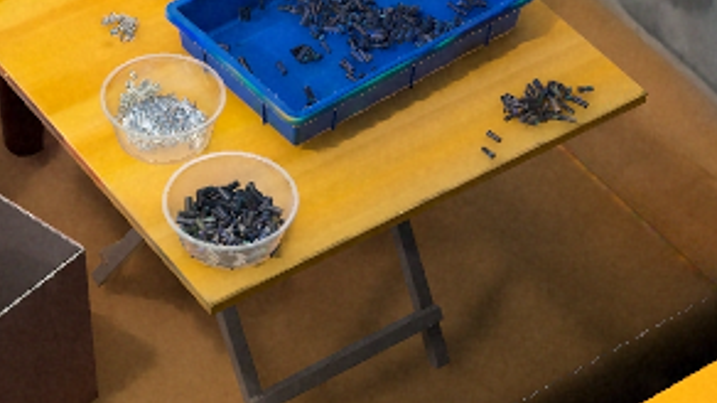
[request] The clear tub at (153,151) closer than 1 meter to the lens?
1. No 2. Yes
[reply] 1.
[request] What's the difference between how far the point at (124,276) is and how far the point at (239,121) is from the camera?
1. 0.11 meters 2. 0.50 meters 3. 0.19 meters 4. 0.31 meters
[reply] 2.
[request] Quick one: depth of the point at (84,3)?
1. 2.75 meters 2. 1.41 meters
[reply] 1.
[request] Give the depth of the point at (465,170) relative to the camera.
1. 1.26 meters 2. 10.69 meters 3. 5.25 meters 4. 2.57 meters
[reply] 4.
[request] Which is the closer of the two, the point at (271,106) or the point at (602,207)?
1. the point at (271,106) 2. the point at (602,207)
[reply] 1.
